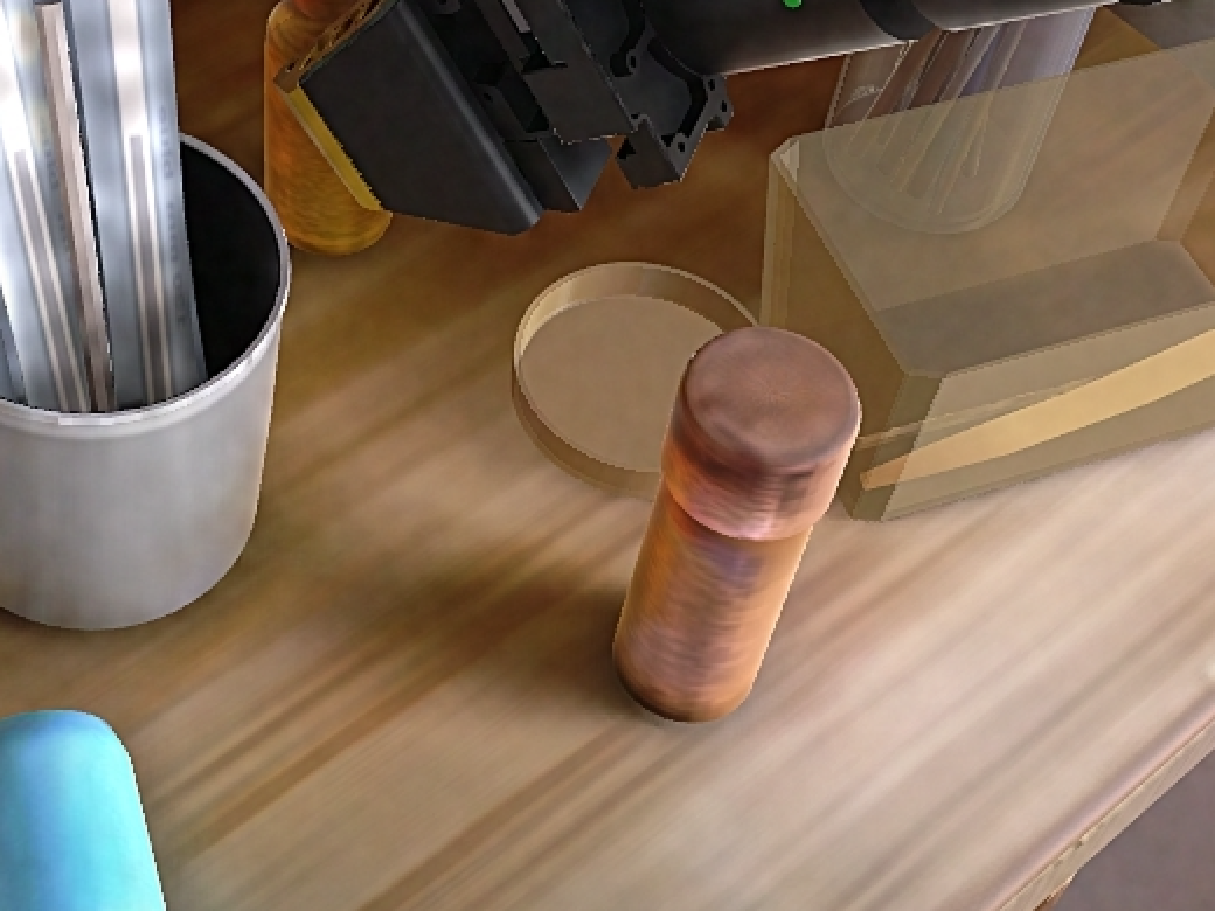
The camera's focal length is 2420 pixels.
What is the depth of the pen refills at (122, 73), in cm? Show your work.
Physical size ≈ 1.9 cm
Opposite edges: (79, 79), (172, 67)
Apparent size = √((172 - 79)² + (79 - 67)²) = 94 px
Depth = focal length × physical size / apparent size = 2420 × 1.9 / 94 = 48.9 cm
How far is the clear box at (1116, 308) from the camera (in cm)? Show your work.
Physical size ≈ 9.1 cm
Opposite edges: (1052, 77), (1154, 443)
Apparent size = √((1154 - 1052)² + (443 - 77)²) = 380 px
Depth = focal length × physical size / apparent size = 2420 × 9.1 / 380 = 58.0 cm
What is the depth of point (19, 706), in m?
0.508
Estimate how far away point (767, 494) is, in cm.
45.2
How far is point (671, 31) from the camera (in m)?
0.488
